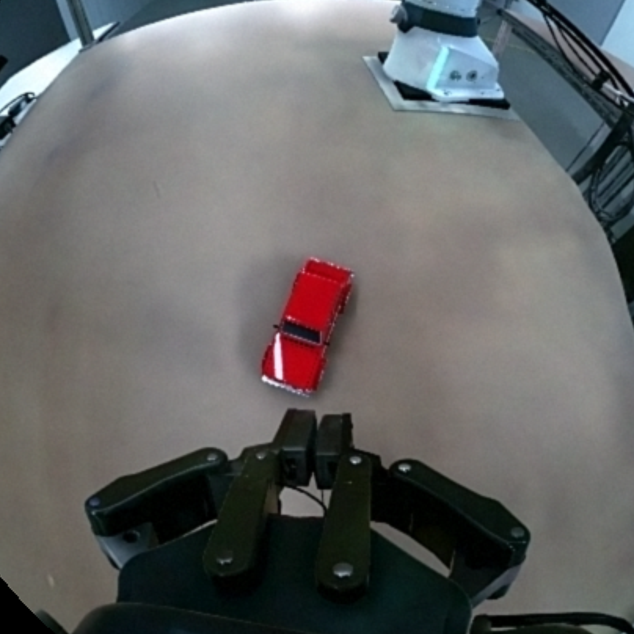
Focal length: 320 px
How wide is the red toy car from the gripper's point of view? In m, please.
0.039
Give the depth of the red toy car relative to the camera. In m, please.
0.231
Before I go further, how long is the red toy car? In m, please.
0.108
